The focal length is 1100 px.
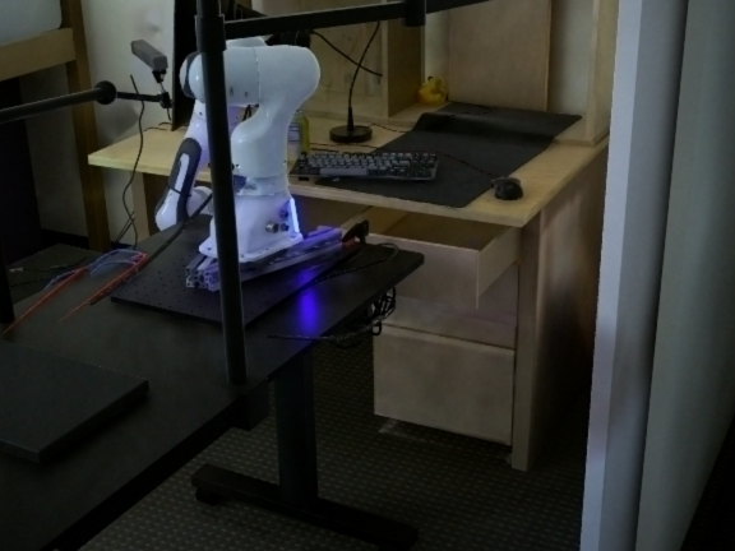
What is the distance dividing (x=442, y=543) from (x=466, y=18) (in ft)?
4.941

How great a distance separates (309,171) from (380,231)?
247 mm

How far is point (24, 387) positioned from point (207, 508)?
42.58 inches

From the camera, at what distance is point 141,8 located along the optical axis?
12.340 ft

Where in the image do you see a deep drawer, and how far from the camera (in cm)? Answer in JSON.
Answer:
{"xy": [468, 394], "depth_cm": 286.4}

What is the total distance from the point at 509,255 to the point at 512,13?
0.876 metres

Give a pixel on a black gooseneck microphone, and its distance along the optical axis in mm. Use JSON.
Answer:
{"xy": [348, 133], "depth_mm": 3014}

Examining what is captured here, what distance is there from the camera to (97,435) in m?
1.659

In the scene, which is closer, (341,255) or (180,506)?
(341,255)

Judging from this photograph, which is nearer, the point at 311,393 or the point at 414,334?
the point at 311,393

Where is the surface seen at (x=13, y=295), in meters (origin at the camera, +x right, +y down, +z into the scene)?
(-0.915, 0.051, 2.827)

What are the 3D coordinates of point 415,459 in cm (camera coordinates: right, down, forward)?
(12.7, 49.1, 293.4)

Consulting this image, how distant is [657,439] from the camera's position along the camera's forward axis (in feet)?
6.872

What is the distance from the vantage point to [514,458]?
113.10 inches

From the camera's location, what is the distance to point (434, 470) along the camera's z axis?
2888mm

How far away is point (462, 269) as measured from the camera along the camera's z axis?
7.926ft

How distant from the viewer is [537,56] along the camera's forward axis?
3136 mm

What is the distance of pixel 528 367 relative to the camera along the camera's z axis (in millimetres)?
2753

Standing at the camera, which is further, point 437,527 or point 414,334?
point 414,334
